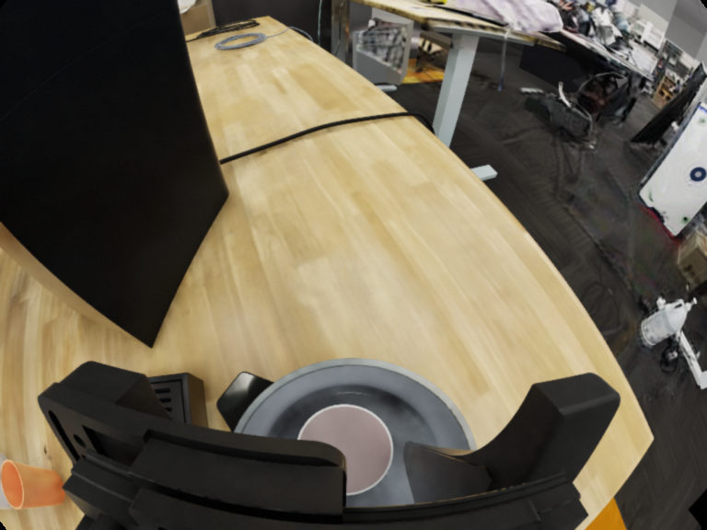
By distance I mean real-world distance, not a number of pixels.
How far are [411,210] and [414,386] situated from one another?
0.610 feet

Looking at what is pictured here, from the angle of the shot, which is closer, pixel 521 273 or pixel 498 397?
pixel 498 397

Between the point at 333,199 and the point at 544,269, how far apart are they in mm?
225

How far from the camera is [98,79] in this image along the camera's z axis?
98 mm

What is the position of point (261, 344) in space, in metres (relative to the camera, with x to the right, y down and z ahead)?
(-0.068, 0.059, 0.212)

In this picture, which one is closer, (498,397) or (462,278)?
(498,397)

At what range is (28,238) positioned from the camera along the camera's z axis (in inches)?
3.25

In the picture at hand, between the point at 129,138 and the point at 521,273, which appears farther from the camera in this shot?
the point at 521,273

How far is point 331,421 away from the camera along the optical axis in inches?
5.61

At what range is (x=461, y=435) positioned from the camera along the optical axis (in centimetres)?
13.1

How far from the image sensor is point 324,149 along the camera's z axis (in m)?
0.341

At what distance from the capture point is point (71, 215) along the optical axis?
109 mm

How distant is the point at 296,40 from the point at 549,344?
2.783 feet

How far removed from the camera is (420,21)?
0.599m

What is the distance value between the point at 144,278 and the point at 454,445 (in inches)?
9.14

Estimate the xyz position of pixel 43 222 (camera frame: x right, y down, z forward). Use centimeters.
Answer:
(-15.4, -2.1, 9.1)

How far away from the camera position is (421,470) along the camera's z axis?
0.105 m
